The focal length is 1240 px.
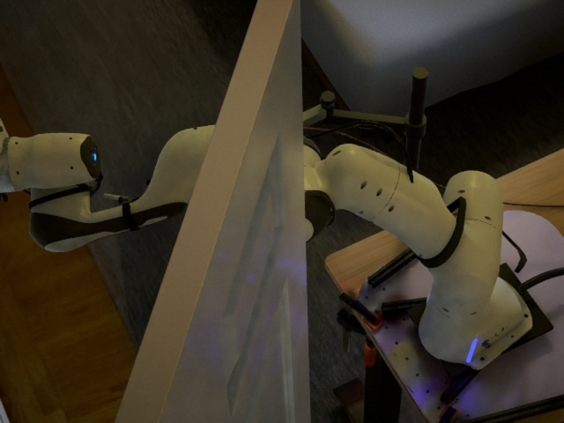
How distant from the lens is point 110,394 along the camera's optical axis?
326.6cm

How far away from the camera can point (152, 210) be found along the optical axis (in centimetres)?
200.4

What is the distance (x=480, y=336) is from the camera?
232.9 cm

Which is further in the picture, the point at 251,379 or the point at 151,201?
the point at 151,201

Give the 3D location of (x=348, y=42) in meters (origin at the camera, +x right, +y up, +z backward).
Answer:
(0.174, 0.442, -3.241)

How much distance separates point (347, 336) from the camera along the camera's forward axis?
261.9 cm

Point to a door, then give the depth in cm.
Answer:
(218, 305), 113.7 cm

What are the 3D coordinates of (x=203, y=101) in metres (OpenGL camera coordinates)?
(-0.244, 0.339, -3.824)

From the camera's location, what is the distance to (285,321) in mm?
1630

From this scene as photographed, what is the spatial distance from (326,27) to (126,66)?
0.861 metres

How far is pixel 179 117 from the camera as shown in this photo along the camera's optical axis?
379.1 cm

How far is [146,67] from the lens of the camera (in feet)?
12.838

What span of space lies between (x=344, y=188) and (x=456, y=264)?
0.763 ft

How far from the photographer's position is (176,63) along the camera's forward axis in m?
3.919

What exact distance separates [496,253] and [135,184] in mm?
1751

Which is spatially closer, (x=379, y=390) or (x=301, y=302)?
(x=301, y=302)

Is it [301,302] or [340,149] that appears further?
[340,149]

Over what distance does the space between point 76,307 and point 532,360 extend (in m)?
1.460
